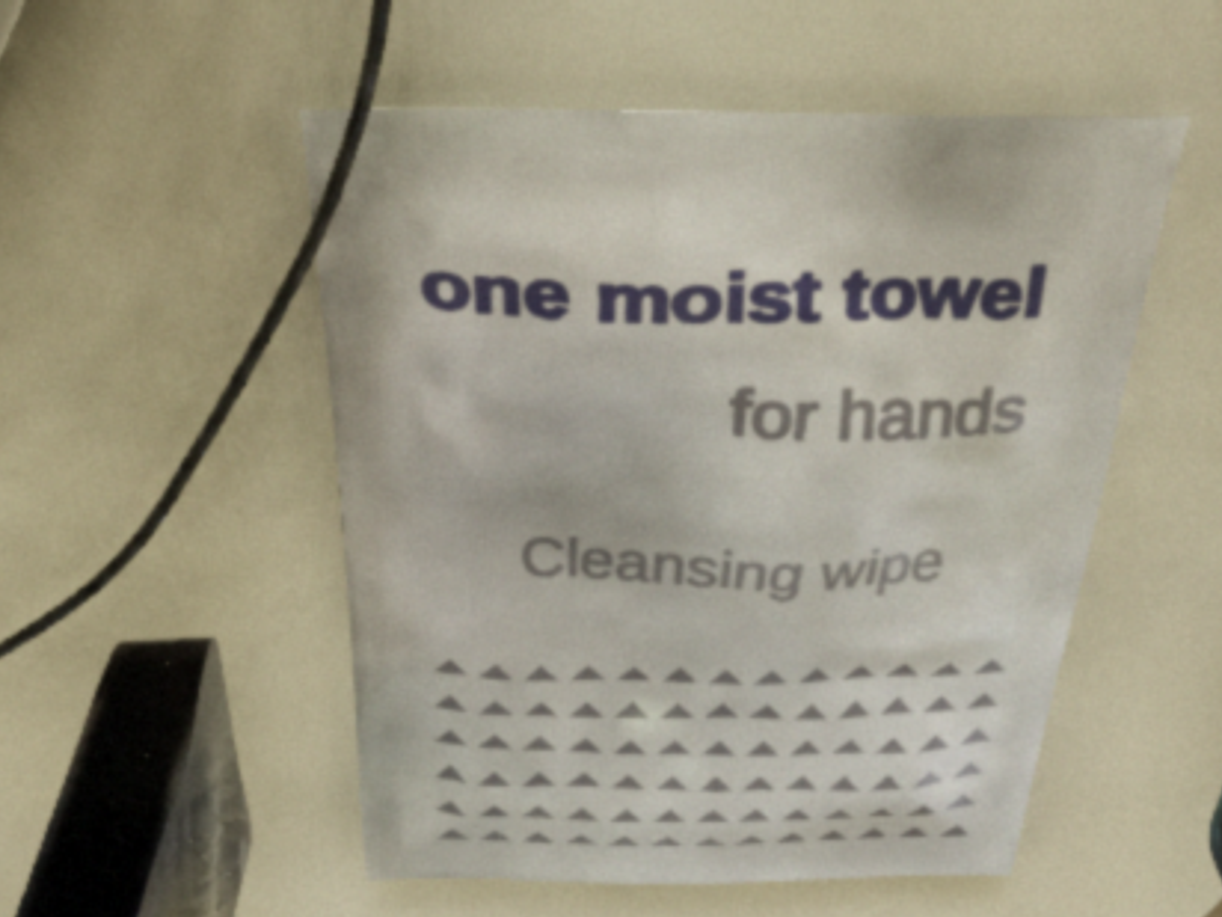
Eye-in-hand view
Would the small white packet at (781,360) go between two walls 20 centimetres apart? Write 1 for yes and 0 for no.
1
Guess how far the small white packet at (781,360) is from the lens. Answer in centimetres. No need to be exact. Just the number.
13
